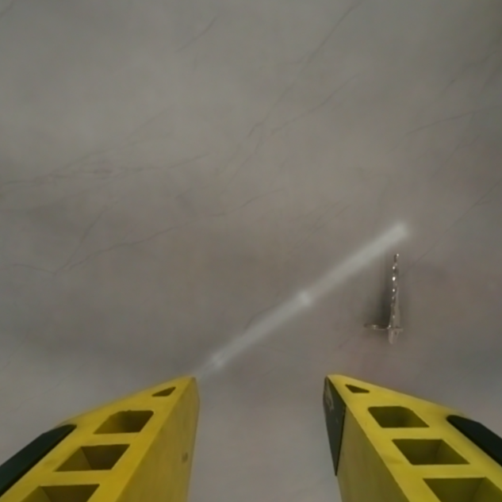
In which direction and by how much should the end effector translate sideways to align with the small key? 6.9 cm right.
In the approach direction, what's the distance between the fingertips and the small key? Approximately 5.0 cm.
